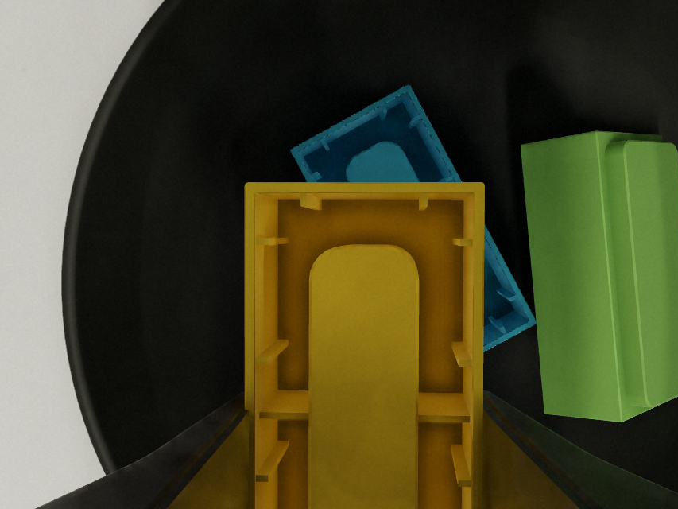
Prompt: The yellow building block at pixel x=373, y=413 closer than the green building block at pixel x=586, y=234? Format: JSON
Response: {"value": true}

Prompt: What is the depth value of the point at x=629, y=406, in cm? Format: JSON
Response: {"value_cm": 17.0}

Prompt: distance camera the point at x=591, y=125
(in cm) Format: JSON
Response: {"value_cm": 20.2}

